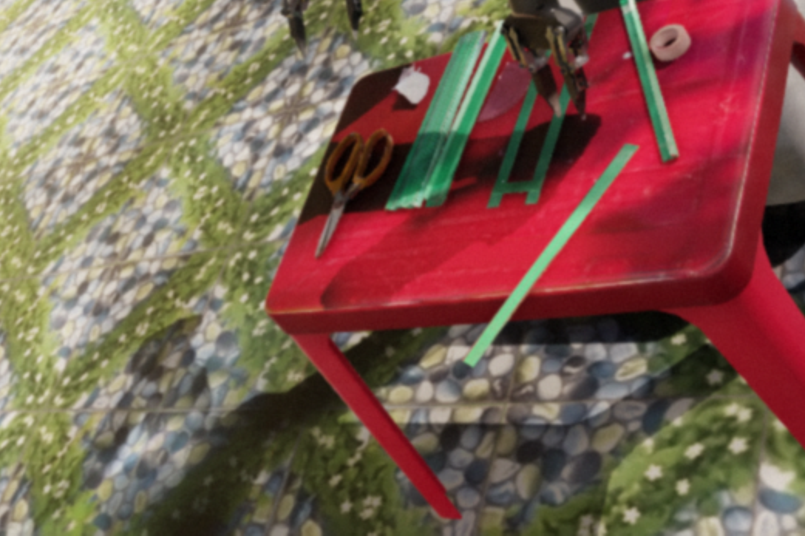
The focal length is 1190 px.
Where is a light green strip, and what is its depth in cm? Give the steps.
Position in the image: (481, 348)
Edges: (466, 364), (631, 145)
Size in the image = √((631 - 466)² + (364 - 145)²) = 274 px
Actual size ≈ 30.3 cm
Distance from the camera = focal length · actual size / size in the image = 1190 · 30.3 / 274 = 131.6 cm
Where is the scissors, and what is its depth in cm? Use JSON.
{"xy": [339, 200], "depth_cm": 158.0}
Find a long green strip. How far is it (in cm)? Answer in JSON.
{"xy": [468, 118], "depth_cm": 152.3}
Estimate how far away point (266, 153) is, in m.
2.77
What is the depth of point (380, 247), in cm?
147.4
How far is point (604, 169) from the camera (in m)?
1.31
